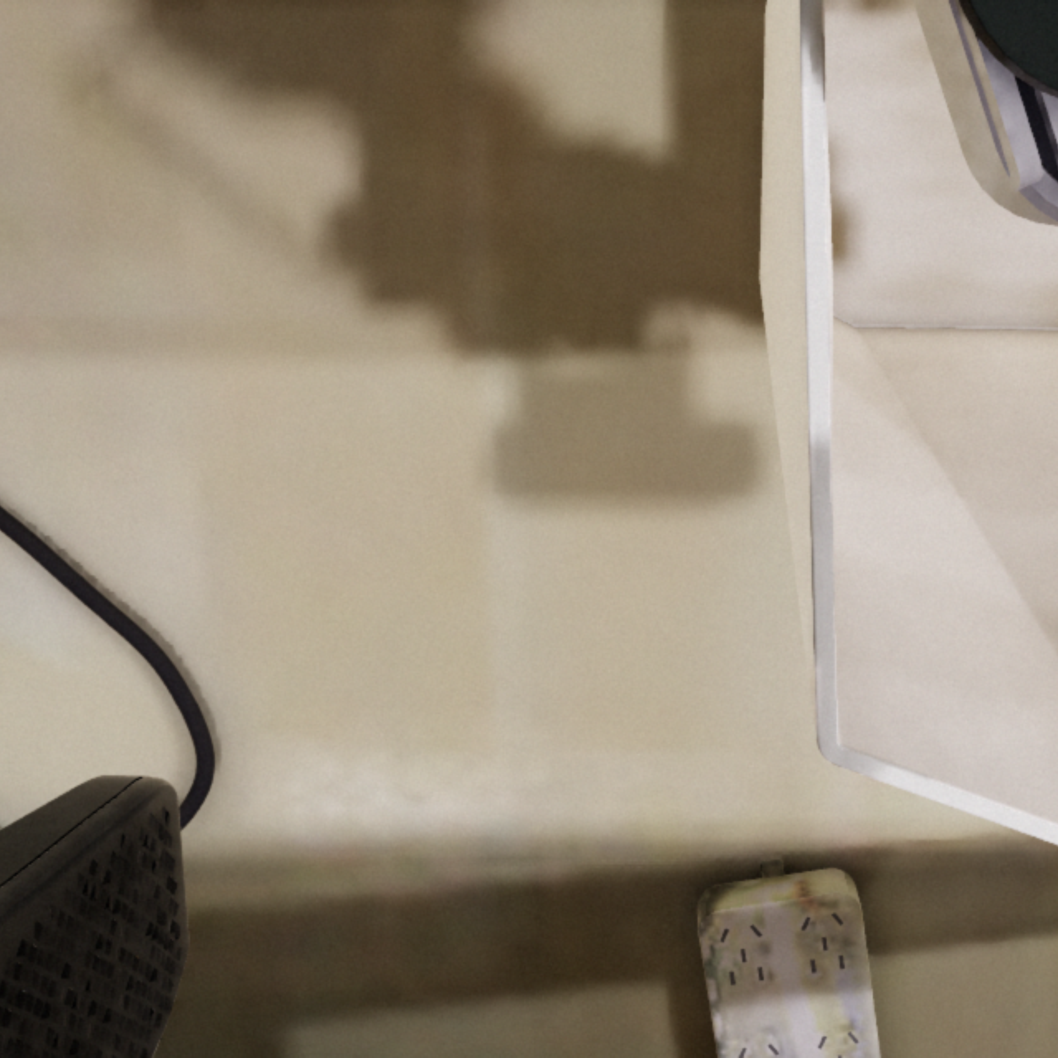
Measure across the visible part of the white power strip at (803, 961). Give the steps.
Physical size ≈ 7.2 cm
Opposite edges: (704, 974), (867, 953)
Size in the image = sqrt((867 - 704)^2 + (974 - 953)^2) = 164 px
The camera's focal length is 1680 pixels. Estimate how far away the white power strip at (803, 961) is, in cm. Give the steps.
Distance = focal length * physical size / size in the image = 1680 * 7.2 / 164 = 73.8 cm
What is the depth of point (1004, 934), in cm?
77.4
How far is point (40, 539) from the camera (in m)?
0.699
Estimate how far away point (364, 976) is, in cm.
76.4
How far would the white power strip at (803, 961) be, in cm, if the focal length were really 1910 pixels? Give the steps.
Distance = focal length * physical size / size in the image = 1910 * 7.2 / 164 = 83.9 cm
